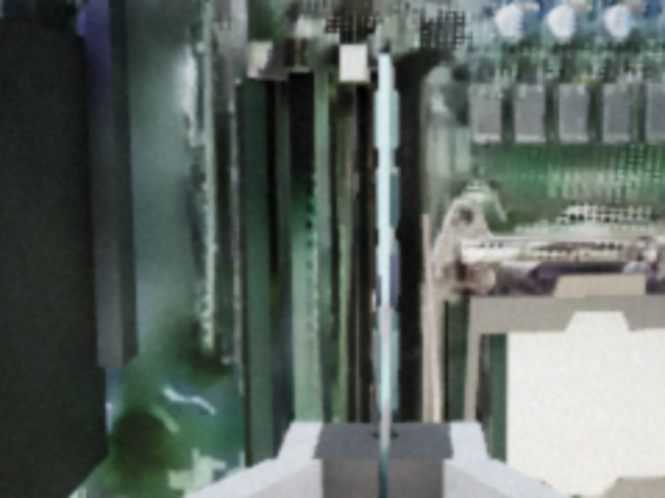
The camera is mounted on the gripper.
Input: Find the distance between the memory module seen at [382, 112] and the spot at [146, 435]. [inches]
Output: Estimated: 5.3 in.
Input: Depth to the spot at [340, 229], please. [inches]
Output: Roughly 7.8 in from the viewpoint.
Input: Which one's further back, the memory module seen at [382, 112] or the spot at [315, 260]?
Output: The spot at [315, 260], by depth.
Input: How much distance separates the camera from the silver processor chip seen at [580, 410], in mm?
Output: Around 197 mm.
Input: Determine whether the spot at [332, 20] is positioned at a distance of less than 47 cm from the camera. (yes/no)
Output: yes
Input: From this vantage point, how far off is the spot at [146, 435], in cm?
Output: Around 22.1 cm.
